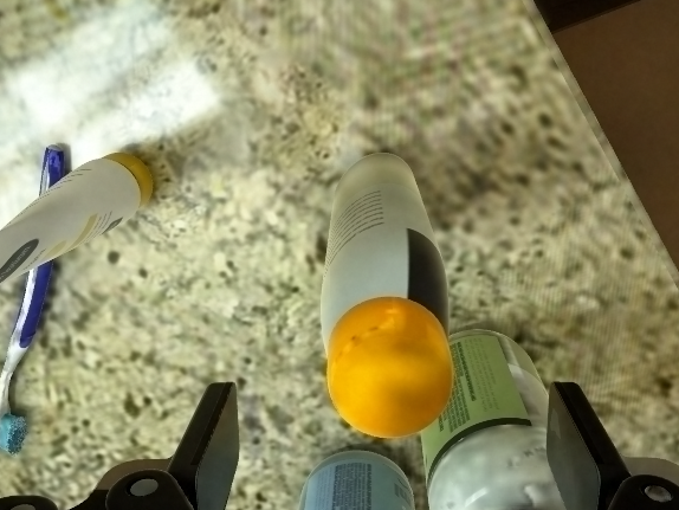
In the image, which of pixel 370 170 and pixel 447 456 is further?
pixel 370 170

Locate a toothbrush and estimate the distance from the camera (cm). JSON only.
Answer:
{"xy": [36, 282], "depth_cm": 36.1}

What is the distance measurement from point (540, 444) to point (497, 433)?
0.056 feet

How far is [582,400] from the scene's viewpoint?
0.473 ft

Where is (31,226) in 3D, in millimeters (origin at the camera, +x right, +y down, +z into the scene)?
(-100, -9, 223)

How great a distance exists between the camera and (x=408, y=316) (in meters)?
0.172

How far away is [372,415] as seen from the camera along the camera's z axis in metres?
0.170

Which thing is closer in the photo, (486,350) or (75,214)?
(75,214)

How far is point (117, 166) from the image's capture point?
0.320 metres

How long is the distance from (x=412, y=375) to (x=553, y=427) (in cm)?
3.6

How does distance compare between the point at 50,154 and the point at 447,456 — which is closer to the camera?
the point at 447,456

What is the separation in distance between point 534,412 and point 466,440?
3.5cm

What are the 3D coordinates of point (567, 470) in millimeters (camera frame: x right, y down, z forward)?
(49, 47, 141)

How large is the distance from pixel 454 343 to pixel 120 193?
0.596ft

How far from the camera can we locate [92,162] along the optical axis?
31.5 centimetres

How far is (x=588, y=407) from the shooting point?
0.464 feet

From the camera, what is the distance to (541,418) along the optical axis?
0.281 meters

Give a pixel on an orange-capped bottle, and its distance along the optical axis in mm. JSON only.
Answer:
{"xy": [383, 228], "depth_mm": 218}

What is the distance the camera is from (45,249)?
0.825ft
